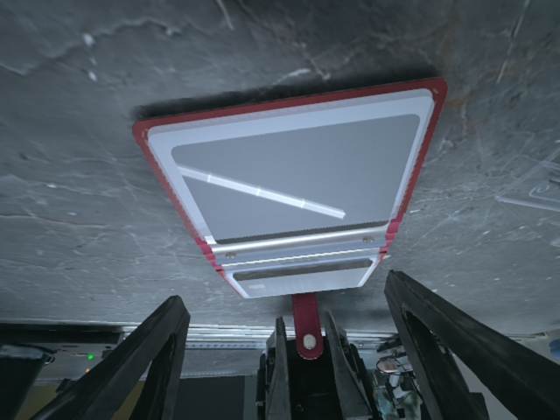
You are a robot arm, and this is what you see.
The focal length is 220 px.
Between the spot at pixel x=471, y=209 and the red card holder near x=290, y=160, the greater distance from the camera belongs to the spot at pixel x=471, y=209.
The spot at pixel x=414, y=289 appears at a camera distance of 82 mm.
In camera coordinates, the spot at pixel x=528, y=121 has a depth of 87 mm.
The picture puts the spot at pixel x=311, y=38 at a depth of 63 mm.
